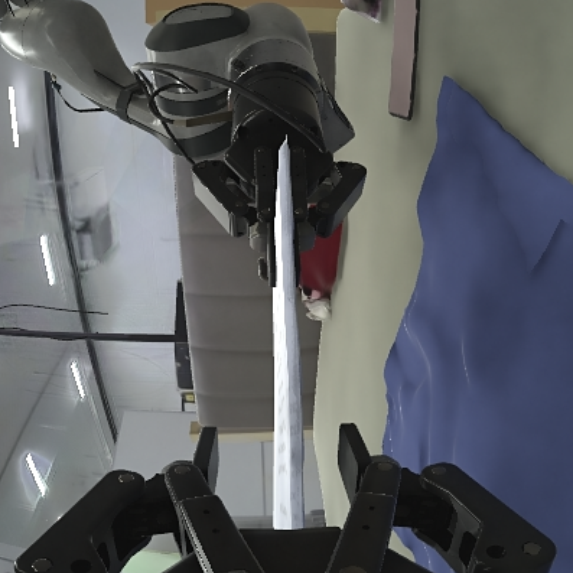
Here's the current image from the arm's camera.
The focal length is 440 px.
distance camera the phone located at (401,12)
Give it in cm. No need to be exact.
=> 42 cm.
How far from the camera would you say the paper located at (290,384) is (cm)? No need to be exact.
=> 18 cm.
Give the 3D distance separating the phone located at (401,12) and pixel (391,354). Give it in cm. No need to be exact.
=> 41 cm.
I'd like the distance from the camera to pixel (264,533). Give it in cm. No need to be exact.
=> 11 cm.
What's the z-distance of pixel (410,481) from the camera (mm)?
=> 139 mm.
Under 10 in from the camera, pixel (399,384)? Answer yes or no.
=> No.
